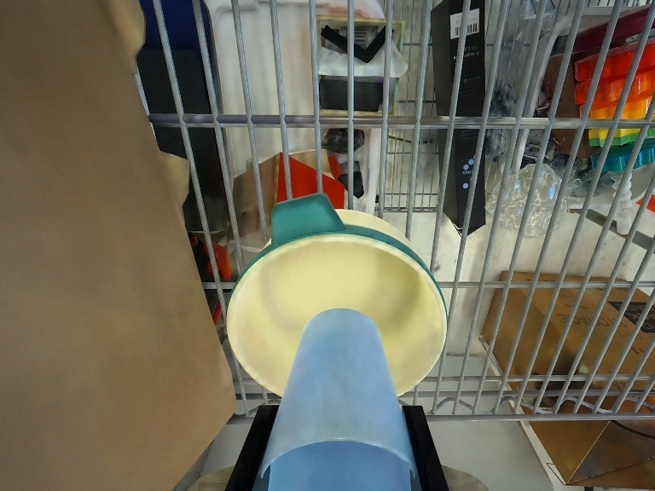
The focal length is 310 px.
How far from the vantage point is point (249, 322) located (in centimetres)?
20.7

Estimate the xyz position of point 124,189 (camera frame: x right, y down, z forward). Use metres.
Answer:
(-0.112, -0.031, 0.185)

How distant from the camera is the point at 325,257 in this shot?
223 mm

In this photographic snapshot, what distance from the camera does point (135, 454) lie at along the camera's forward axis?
214 mm

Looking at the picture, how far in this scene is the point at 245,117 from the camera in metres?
0.189

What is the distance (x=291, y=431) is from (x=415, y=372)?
0.415ft

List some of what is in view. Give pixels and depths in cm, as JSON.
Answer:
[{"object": "light blue cup", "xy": [349, 396], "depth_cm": 9.8}]

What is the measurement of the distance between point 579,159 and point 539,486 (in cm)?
84.3

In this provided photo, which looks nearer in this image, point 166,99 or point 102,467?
point 102,467

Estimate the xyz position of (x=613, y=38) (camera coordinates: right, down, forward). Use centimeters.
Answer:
(43.7, -31.5, 44.5)

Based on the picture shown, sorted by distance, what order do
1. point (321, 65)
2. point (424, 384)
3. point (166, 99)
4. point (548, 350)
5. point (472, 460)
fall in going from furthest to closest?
1. point (424, 384)
2. point (472, 460)
3. point (548, 350)
4. point (166, 99)
5. point (321, 65)

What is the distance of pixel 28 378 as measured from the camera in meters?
0.160

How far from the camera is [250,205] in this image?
0.399 meters

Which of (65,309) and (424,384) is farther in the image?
(424,384)

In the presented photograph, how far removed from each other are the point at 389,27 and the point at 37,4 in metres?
0.159

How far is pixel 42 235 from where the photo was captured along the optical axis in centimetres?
15.6

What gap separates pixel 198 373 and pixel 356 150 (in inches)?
18.01

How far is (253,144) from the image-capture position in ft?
0.641
